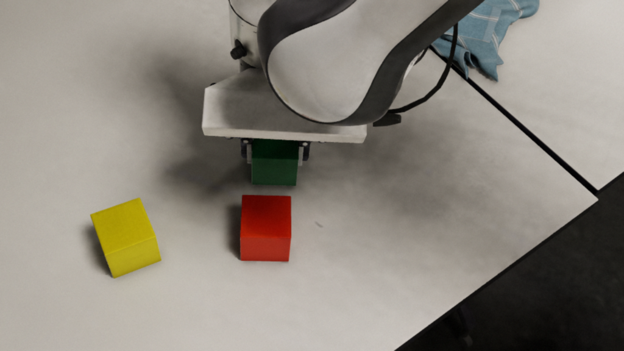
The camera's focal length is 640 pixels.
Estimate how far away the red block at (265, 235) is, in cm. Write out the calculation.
Physical size ≈ 6.8 cm
Edge pixels: (265, 195), (265, 261)
Size in pixels = 261 - 195 = 66 px
Distance = focal length × physical size / size in pixels = 640 × 6.8 / 66 = 65.9 cm
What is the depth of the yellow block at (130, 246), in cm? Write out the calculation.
Physical size ≈ 6.8 cm
Edge pixels: (115, 205), (139, 269)
Size in pixels = √((139 - 115)² + (269 - 205)²) = 68 px
Distance = focal length × physical size / size in pixels = 640 × 6.8 / 68 = 64.0 cm
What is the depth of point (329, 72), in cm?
37.8
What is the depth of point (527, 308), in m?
1.46
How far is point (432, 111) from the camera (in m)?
0.79
